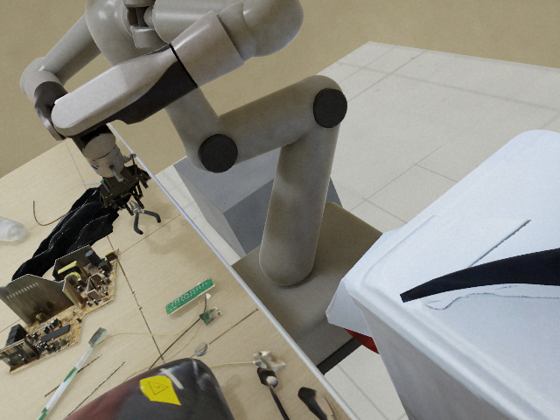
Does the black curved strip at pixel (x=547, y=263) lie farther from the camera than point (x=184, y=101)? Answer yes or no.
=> No.
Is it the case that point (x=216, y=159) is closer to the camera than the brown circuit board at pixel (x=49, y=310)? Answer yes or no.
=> No.
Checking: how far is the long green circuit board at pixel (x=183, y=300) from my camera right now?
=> 89 cm.
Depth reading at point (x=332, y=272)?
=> 160 cm.
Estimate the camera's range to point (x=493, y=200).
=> 90 cm.
